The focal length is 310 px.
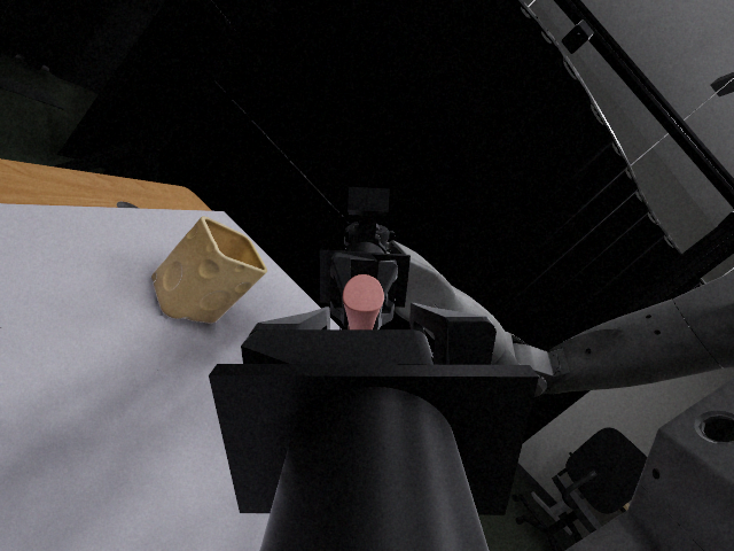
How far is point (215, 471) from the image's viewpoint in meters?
0.283

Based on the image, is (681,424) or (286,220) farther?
(286,220)

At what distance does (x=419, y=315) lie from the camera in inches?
6.69

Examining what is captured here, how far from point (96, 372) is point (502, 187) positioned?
1768mm

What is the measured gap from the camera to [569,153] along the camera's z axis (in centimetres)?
163.3

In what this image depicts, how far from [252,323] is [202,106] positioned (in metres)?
1.599

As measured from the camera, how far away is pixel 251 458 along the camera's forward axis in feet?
0.355

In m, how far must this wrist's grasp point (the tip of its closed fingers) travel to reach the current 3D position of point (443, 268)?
1.590

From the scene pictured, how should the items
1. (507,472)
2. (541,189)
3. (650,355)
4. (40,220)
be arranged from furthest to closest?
(541,189), (650,355), (40,220), (507,472)

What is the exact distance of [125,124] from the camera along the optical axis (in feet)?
4.995

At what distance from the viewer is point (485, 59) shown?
4.962 ft

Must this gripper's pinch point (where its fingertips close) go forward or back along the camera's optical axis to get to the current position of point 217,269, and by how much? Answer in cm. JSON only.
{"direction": "forward", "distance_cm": 15.2}

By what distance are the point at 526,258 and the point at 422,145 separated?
34.89 inches

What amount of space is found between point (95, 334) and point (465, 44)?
183.5 centimetres

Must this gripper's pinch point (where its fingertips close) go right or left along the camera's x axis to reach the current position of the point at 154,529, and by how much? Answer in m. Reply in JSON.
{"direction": "left", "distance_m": 0.154}

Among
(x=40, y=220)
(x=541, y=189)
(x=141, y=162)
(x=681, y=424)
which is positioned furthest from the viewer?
(x=541, y=189)

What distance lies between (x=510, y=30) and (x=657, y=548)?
193.4 centimetres

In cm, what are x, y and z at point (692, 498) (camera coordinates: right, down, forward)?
(27.5, 18.9, 26.1)

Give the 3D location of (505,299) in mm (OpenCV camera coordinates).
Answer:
(833, 142, 1857)

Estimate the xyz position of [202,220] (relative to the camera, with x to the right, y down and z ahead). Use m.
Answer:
(-0.198, -0.065, 0.370)

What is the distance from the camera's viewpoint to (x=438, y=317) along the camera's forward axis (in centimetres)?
13.2

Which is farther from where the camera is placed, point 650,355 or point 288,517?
point 650,355

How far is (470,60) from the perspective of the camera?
1.519 meters

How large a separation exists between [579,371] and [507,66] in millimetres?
1563

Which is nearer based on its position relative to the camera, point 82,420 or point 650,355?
point 82,420

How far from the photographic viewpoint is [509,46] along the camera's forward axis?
1480 mm

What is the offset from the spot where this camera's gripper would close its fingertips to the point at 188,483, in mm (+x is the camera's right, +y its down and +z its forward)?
(-152, 149, 57)
